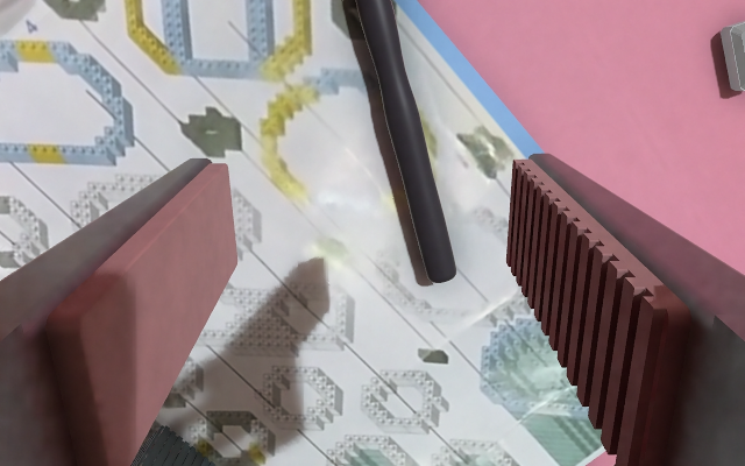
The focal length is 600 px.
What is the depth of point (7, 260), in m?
0.21
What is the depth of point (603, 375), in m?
0.06
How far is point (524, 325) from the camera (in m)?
0.21
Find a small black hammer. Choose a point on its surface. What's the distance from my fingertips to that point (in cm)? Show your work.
Where the fingertips would meet: at (370, 208), depth ≈ 10.9 cm
Small black hammer: at (406, 132), depth ≈ 18.3 cm
Forward = object depth - fingertip depth = 18.3 - 10.9 = 7.4 cm
Right of the fingertips ≈ 1.1 cm
Down from the fingertips ≈ -2.6 cm
Straight-line distance = √(forward² + right² + down²) = √(7.4² + 1.1² + (-2.6)²) = 7.9 cm
